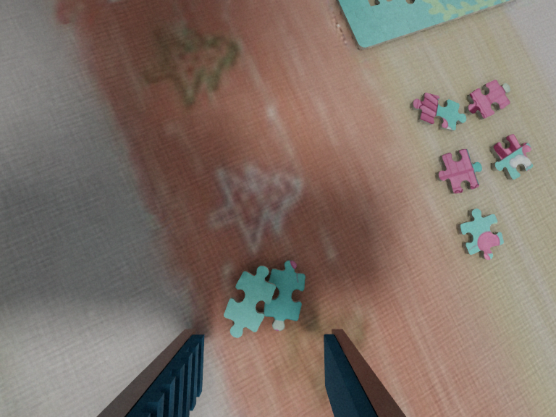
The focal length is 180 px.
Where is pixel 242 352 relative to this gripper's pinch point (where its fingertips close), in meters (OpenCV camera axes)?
(-0.010, 0.012, 0.018)

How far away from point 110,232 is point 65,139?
43 millimetres

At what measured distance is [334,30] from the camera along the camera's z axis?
0.295ft

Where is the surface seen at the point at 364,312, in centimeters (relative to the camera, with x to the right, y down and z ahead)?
(3.9, 4.7, 8.1)

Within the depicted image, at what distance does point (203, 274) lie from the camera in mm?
75

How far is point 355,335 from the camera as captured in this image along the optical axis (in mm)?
79

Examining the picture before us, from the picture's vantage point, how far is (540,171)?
0.10 m

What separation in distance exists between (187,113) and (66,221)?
2.58 inches

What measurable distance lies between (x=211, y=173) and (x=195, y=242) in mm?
30

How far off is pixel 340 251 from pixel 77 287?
0.11 m

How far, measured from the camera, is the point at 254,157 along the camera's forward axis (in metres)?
0.08

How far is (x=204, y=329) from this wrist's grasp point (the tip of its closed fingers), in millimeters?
31

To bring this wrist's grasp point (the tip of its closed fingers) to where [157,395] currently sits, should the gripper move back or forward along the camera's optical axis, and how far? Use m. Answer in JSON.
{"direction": "back", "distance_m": 0.021}

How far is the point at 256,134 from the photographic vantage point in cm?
8.2

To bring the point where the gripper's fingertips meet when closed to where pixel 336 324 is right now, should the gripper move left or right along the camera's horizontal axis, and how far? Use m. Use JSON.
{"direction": "right", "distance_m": 0.030}

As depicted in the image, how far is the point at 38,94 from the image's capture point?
2.93 inches

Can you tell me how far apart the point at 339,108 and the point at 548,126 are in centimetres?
11.9

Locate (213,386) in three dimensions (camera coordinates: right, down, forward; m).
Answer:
(-0.026, 0.072, 0.072)

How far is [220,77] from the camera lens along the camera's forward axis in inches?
3.25

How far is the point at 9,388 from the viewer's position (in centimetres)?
6.6

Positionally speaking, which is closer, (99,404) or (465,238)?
(99,404)

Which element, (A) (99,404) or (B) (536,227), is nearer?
(A) (99,404)

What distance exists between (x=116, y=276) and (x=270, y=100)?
0.10m

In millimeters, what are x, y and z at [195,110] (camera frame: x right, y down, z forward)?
(-37, -44, 80)
